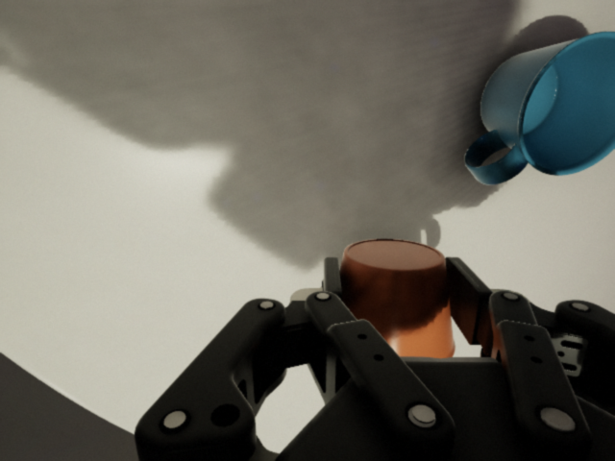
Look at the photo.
Judging from the image, how far is pixel <530, 36> from the blue mug at pixel <549, 109>? [inches] 1.6 inches
In the actual world, pixel <232, 116> is how far from pixel <153, 435>? [inches] 5.4 inches
Pixel <53, 117> vs the blue mug at pixel <549, 109>: is the first one farther from the camera? No
How far would I have to move to get from pixel <256, 192> to pixel <404, 11> in a straight line? [inches] 4.3 inches
distance from camera to pixel <256, 192>? [inches] 7.5 inches
How far does the camera sit from pixel <404, 11>? [inches] 6.5 inches
I need to know which is nearer the camera, pixel <232, 116> or pixel <567, 193>. Pixel <232, 116>
How far is pixel <153, 435> from me, looking through this camera? [inches] 2.8 inches
